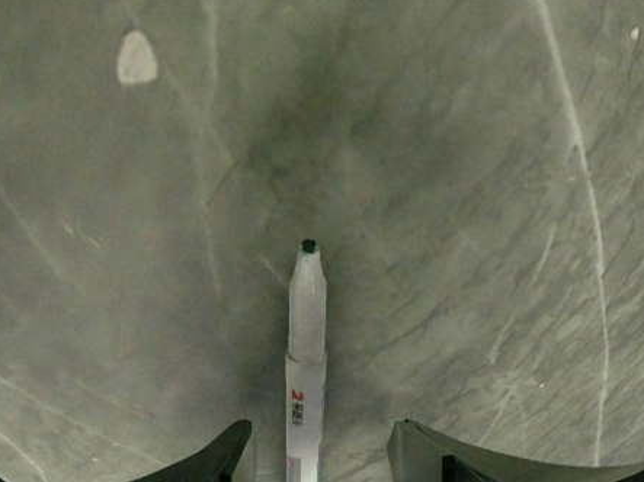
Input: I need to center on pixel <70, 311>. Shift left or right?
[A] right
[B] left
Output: [B]
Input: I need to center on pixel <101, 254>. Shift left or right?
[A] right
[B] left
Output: [B]
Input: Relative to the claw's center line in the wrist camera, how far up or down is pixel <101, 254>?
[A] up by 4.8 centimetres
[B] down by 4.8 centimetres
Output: [A]
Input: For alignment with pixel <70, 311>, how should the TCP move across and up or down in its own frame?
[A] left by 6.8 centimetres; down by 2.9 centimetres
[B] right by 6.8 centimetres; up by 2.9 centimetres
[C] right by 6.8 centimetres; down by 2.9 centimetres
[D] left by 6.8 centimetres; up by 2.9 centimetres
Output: [D]
